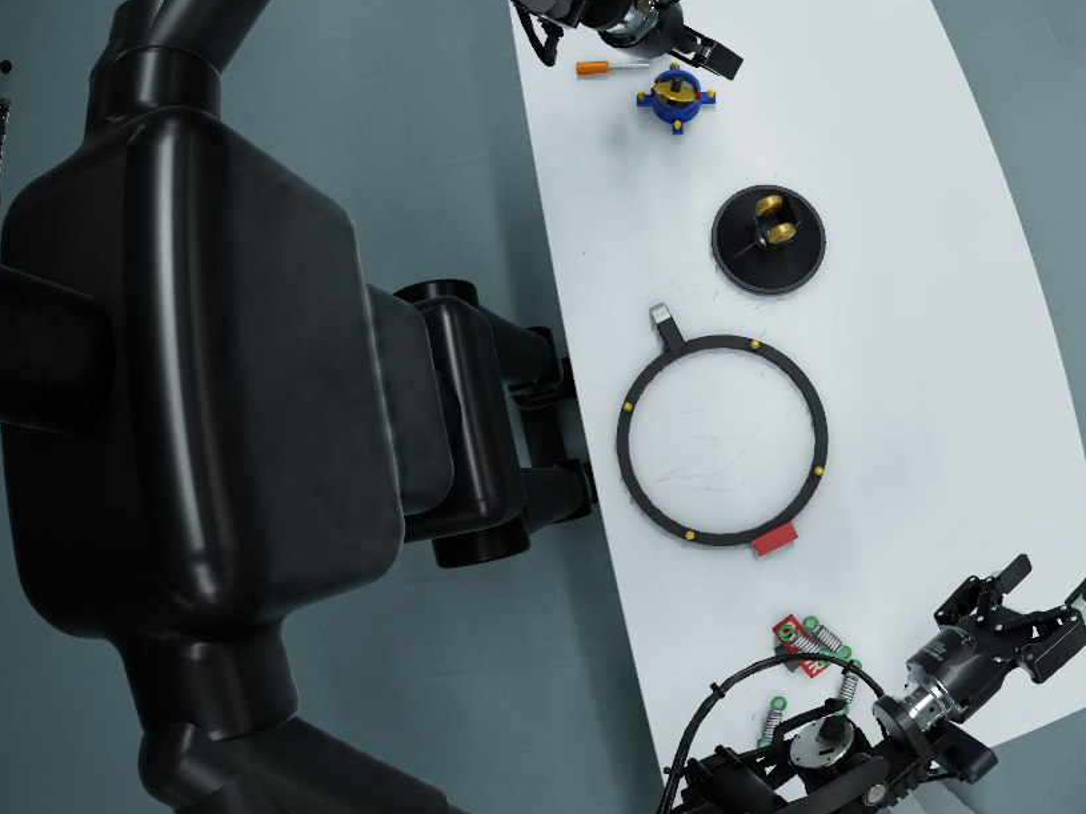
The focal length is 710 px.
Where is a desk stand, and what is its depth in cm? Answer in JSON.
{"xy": [756, 221], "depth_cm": 75.7}
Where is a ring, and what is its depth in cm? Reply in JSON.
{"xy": [764, 536], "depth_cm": 72.2}
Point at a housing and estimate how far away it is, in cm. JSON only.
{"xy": [685, 111], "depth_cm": 81.4}
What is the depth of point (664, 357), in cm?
77.2
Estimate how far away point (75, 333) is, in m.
0.243
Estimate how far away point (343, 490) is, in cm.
38.3
